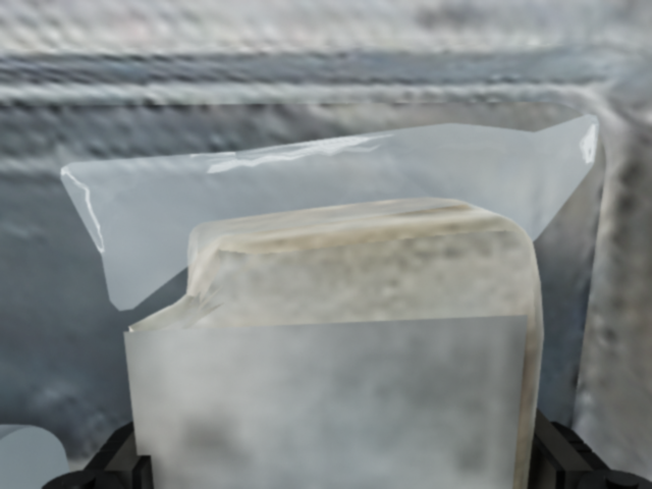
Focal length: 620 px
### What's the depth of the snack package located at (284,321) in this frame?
About 108 mm.

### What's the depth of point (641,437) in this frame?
About 154 mm.

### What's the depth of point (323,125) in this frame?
About 143 mm.

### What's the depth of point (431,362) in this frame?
About 109 mm.

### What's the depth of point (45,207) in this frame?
About 150 mm.

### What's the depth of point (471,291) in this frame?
About 106 mm.

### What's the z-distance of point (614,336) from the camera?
About 154 mm.

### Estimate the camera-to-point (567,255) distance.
About 153 mm.

